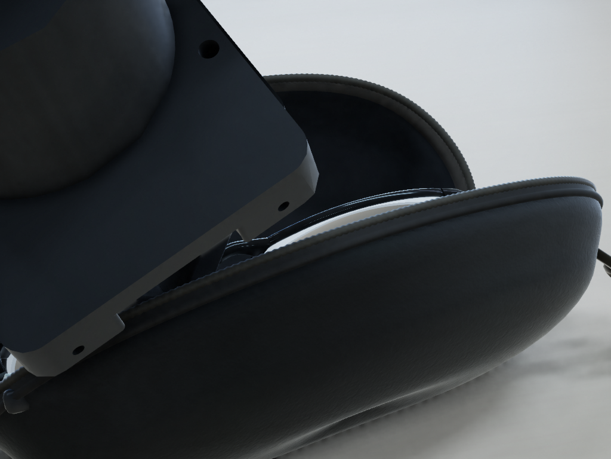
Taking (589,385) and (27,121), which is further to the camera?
(589,385)

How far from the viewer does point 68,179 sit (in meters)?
0.29

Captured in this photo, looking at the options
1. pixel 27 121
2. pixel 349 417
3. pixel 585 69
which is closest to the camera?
pixel 27 121

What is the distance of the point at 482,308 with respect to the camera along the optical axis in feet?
1.19

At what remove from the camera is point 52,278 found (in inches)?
11.33

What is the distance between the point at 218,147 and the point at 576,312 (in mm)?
180

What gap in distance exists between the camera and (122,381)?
322mm

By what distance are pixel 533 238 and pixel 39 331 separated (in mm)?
131

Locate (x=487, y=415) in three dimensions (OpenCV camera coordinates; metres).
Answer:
(0.044, 0.045, 0.396)

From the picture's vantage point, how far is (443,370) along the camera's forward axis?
0.37 m

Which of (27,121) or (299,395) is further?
(299,395)

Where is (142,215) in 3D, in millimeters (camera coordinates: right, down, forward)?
(-29, -2, 290)

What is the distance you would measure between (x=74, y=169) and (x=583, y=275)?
0.15 m

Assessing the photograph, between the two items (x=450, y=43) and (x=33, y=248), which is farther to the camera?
(x=450, y=43)

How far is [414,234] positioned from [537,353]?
9.0 centimetres

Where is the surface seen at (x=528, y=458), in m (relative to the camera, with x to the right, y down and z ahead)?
(0.052, 0.053, 0.379)

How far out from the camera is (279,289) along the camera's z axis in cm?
33.0

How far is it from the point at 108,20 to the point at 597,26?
436mm

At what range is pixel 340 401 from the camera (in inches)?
13.90

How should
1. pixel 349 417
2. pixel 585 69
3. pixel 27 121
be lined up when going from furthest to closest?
pixel 585 69, pixel 349 417, pixel 27 121

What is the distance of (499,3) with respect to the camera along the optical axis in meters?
0.70

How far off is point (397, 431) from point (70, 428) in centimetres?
9.3

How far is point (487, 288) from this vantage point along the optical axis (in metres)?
0.36
